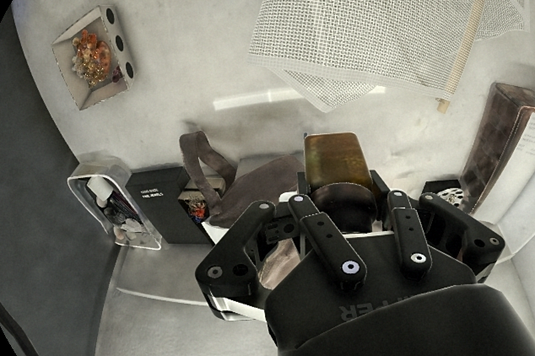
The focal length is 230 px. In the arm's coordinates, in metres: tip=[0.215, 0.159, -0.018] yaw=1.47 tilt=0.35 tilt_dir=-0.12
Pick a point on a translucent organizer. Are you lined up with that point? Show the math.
Translucent organizer: pixel (95, 169)
Where the gripper would land: (329, 154)
Gap right in the picture ~ -0.361 m
Gap up in the picture ~ -0.065 m
Picture right, in the arm's axes = (cos(yaw), sin(yaw)) = (cos(1.47), sin(1.47)) = (0.101, 0.995)
Picture up, in the arm's axes = (-sin(yaw), cos(yaw)) = (-0.995, 0.101)
Move = gap right * picture right + gap up * picture up = -0.361 * (0.101, 0.995) + (-0.065) * (-0.995, 0.101) = (0.028, -0.366) m
Target = tip + move = (0.215, 0.159) + (0.028, -0.366) = (0.243, -0.207) m
Distance to move = sqrt(0.028**2 + (-0.366)**2) = 0.367 m
Lined up (within 0.02 m)? 0.367 >= 0.02, so no
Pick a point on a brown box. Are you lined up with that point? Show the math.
Brown box: pixel (515, 100)
Where the gripper would land: (329, 154)
Gap right in the picture ~ 0.250 m
Gap up in the picture ~ 0.054 m
Picture right, in the arm's axes = (cos(yaw), sin(yaw)) = (cos(1.47), sin(1.47)) = (0.101, 0.995)
Picture up, in the arm's axes = (-sin(yaw), cos(yaw)) = (-0.995, 0.101)
Move = gap right * picture right + gap up * picture up = 0.250 * (0.101, 0.995) + 0.054 * (-0.995, 0.101) = (-0.028, 0.254) m
Target = tip + move = (0.215, 0.159) + (-0.028, 0.254) = (0.187, 0.413) m
Distance to move = sqrt((-0.028)**2 + 0.254**2) = 0.256 m
Lined up (within 0.02 m)? 0.256 >= 0.02, so no
